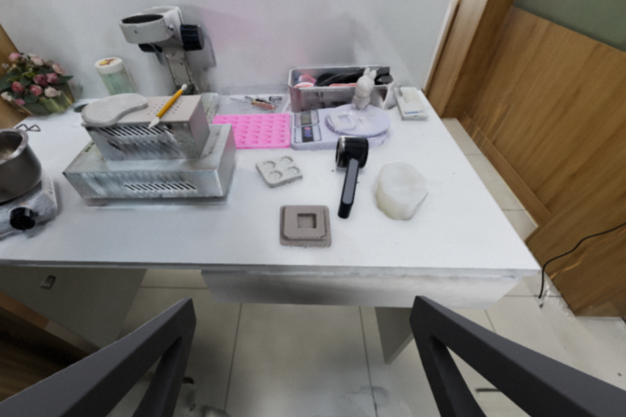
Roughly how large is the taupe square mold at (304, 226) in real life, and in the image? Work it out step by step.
Actual size ≈ 8.0 cm
Edges: (279, 226), (330, 226)
Size in pixels = 330 - 279 = 51 px
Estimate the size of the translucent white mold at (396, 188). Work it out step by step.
Actual size ≈ 8.1 cm
Edges: (378, 178), (422, 203)
Size in pixels = √((422 - 378)² + (203 - 178)²) = 51 px
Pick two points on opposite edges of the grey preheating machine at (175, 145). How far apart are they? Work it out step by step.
Actual size ≈ 26.9 cm
Edges: (83, 147), (235, 145)
Size in pixels = √((235 - 83)² + (147 - 145)²) = 152 px
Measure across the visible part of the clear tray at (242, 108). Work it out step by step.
Actual size ≈ 19.2 cm
Edges: (213, 100), (288, 98)
Size in pixels = √((288 - 213)² + (100 - 98)²) = 75 px
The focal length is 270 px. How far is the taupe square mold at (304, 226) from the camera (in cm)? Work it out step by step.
Depth = focal length · actual size / size in pixels = 270 · 8.0 / 51 = 42.4 cm
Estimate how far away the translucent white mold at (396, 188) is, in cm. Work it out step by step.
Depth = focal length · actual size / size in pixels = 270 · 8.1 / 51 = 42.9 cm
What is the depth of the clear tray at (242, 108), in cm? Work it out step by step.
Depth = focal length · actual size / size in pixels = 270 · 19.2 / 75 = 69.1 cm
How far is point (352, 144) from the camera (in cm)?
49.1
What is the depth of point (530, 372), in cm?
5.8
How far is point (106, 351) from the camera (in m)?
0.071
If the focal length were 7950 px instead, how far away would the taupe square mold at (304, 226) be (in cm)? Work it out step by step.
Depth = focal length · actual size / size in pixels = 7950 · 8.0 / 51 = 1247.1 cm
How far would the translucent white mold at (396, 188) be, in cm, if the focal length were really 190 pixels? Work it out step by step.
Depth = focal length · actual size / size in pixels = 190 · 8.1 / 51 = 30.2 cm
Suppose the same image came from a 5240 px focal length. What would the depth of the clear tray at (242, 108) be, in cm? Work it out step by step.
Depth = focal length · actual size / size in pixels = 5240 · 19.2 / 75 = 1341.4 cm
